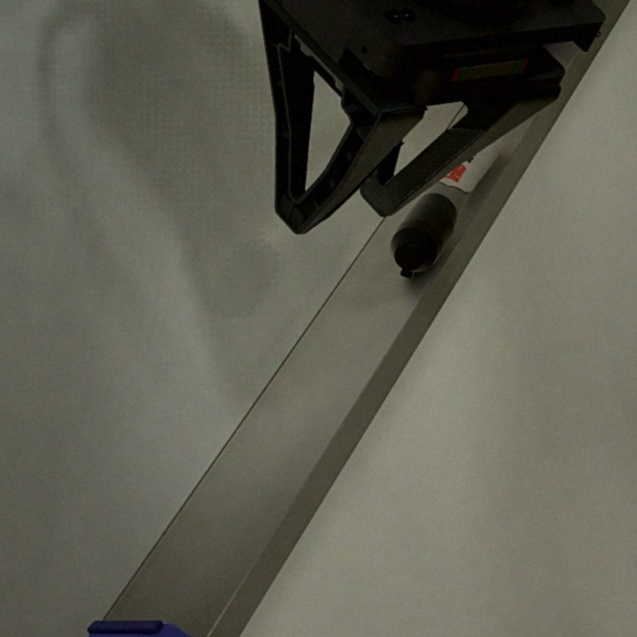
Does the gap between the lens and the spot at (x=376, y=160) exceed 56cm? Answer: yep
What's the camera depth reading for the spot at (x=448, y=292)? Measure in cm. Just the number. Answer: 109.2
From this vantage point, how far off is the spot at (x=467, y=123)? Measure in cm. Just the number. Answer: 100.4
Along the viewing direction, how far away is the spot at (x=302, y=66)? Measure in cm. Just the number. Answer: 98.9
How far away from the viewer does the spot at (x=406, y=66) sit? Measure in cm. Just the number. Answer: 95.0
So how far away from us is the spot at (x=395, y=87) in this picture? Measure in cm. Just the number. Answer: 95.5
Please give distance of the spot at (x=467, y=123) from the spot at (x=409, y=49). Measure in cm. Just the number. Answer: 8.1
So how far is the spot at (x=395, y=87) from the spot at (x=376, y=160)? Measure in cm. Just the number. Answer: 3.0
